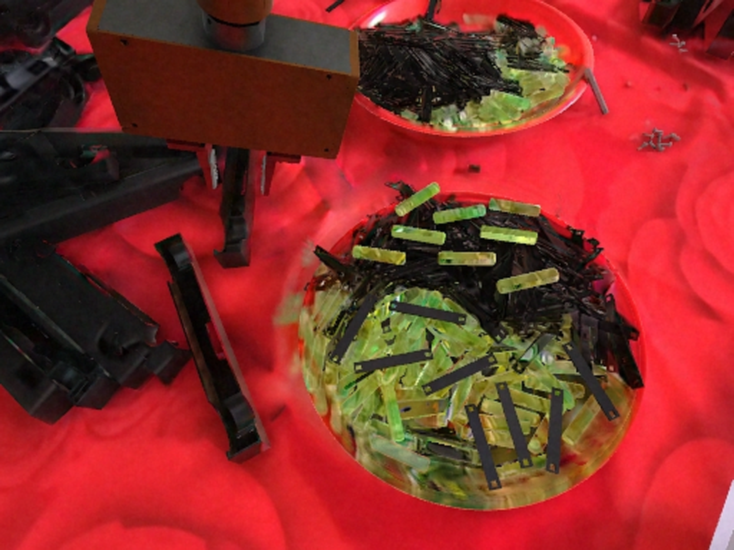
direct distance the translucent green bar at (432, 235)–the strip at (513, 428) = 14 centimetres
the point at (637, 159) vs the strip at (513, 428) nearer = the strip at (513, 428)
Euclidean the point at (710, 483)–the point at (267, 69) = 38 centimetres
the point at (506, 457) → the point at (637, 159) length = 30 centimetres
camera depth of the translucent green bar at (432, 235) = 31 centimetres
est. distance the point at (482, 540) to the point at (425, 337) = 13 centimetres
